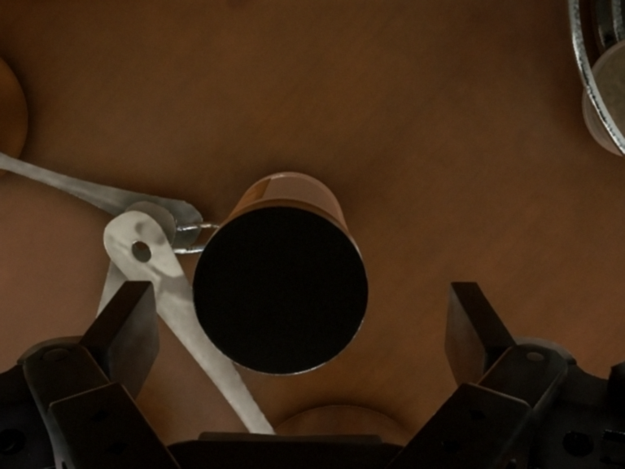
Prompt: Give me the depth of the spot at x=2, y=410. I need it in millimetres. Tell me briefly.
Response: 109 mm, roughly.

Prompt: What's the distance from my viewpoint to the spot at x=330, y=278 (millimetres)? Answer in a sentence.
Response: It's about 150 mm away.

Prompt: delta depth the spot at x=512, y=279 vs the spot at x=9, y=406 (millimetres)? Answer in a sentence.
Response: Depth difference is 135 mm.

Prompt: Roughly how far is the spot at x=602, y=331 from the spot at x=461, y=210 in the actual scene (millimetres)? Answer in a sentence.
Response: It comes to 80 mm.

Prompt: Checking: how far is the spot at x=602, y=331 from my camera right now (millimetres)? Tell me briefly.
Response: 250 mm.

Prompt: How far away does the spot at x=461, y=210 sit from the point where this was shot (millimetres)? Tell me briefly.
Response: About 239 mm.

